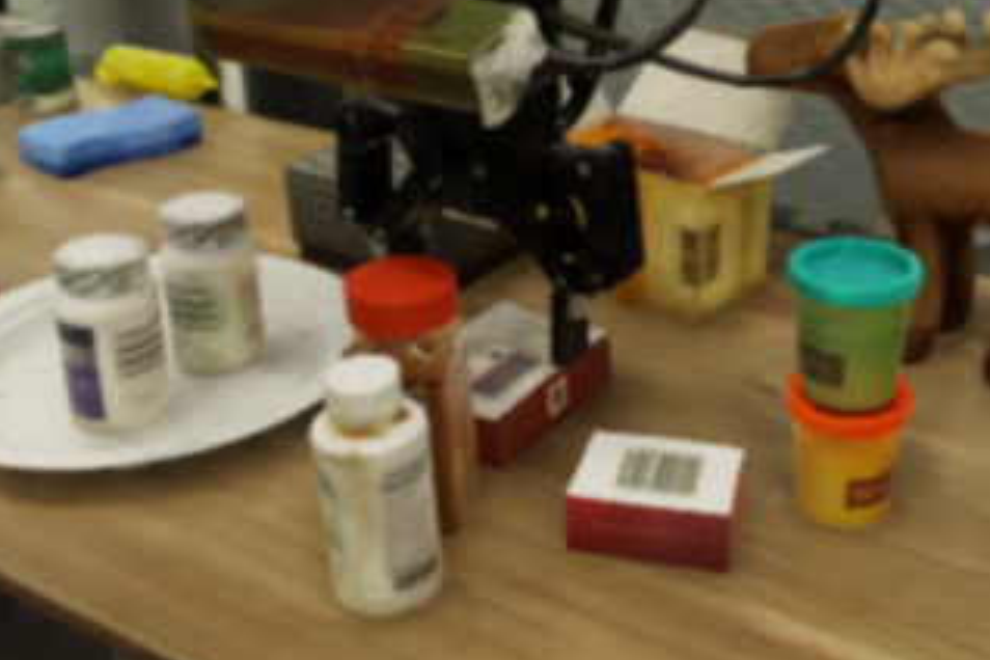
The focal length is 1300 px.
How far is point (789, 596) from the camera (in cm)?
49.4
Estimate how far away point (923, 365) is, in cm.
65.2
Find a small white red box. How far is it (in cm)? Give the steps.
Position in the image: (692, 480)
Opposite edges: (570, 487), (740, 512)
Size in the image = sqrt((740 - 570)**2 + (512 - 487)**2) = 172 px
True size ~ 6.8 cm
Distance = focal length * true size / size in the image = 1300 * 6.8 / 172 = 51.4 cm
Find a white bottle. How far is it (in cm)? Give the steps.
Position in the image: (225, 331)
Opposite edges: (168, 313), (260, 302)
Size in the image = sqrt((260 - 168)**2 + (313 - 302)**2) = 93 px
True size ~ 4.3 cm
Distance = focal length * true size / size in the image = 1300 * 4.3 / 93 = 60.1 cm
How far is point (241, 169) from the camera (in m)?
0.913
